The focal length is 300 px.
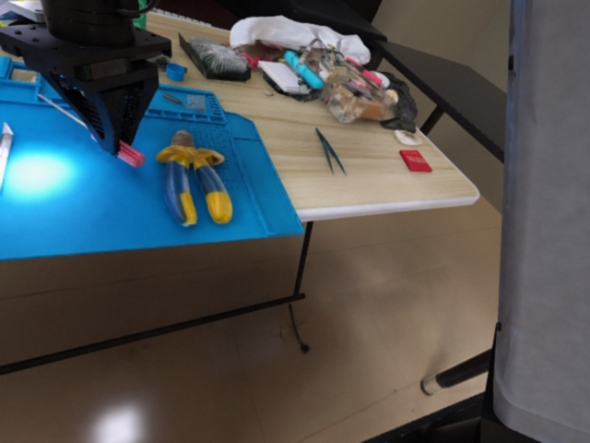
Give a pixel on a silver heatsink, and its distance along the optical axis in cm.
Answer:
[235, 62], 56.6 cm

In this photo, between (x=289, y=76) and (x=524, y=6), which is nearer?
(x=524, y=6)

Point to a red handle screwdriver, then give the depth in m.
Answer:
(126, 153), 0.290 m

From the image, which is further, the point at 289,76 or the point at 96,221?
the point at 289,76

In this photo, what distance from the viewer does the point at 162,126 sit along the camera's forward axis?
1.333ft

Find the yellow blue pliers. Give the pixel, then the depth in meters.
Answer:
(182, 201), 0.313 meters

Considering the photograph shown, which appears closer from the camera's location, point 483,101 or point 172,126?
point 172,126

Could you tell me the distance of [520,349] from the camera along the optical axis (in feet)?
0.401

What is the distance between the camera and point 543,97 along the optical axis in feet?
0.282

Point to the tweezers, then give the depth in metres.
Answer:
(324, 143), 0.521 metres

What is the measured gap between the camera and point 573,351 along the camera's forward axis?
0.110m

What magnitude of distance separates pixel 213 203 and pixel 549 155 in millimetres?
288

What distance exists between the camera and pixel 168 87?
0.463 meters

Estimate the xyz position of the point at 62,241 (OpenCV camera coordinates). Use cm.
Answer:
(-19.9, 1.7, 26.0)

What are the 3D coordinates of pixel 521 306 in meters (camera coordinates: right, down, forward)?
(0.086, 0.033, 0.116)

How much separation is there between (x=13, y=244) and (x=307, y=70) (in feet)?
1.785

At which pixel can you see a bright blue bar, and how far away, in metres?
[313,77], 0.593 metres

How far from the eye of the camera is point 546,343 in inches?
4.54

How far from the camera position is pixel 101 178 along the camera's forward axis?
317 mm

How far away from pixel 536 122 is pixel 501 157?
864 millimetres

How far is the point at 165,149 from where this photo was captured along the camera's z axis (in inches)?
13.85

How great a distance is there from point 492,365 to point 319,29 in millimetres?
757
